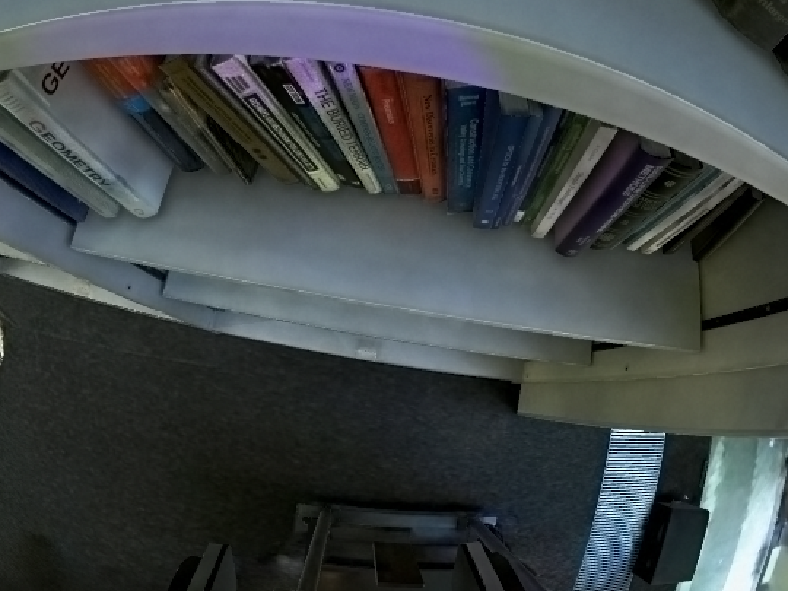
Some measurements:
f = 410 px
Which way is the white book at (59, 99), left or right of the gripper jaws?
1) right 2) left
2)
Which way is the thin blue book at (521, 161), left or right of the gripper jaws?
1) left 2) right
2)
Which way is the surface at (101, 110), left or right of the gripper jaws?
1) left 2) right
1)
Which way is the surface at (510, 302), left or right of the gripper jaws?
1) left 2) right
2)
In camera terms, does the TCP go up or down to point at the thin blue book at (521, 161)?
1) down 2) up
2)
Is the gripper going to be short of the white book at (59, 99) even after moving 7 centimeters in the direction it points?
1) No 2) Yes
2)
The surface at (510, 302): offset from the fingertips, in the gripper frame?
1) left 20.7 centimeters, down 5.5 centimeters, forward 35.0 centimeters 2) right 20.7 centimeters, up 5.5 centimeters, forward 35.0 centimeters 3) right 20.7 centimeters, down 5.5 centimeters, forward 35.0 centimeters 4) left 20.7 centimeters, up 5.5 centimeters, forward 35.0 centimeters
2)
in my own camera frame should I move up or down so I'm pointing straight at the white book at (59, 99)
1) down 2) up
2)
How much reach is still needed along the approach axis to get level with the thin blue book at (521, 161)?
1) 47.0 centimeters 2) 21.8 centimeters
2)
